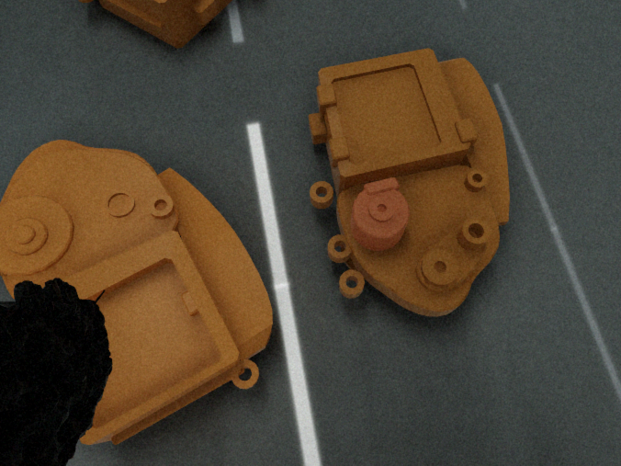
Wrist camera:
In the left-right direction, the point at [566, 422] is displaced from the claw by 2.7 inches right.
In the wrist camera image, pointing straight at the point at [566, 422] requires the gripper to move down.
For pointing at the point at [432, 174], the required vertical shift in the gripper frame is up.
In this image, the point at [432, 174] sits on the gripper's right.
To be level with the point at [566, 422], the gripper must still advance 2.9 inches.
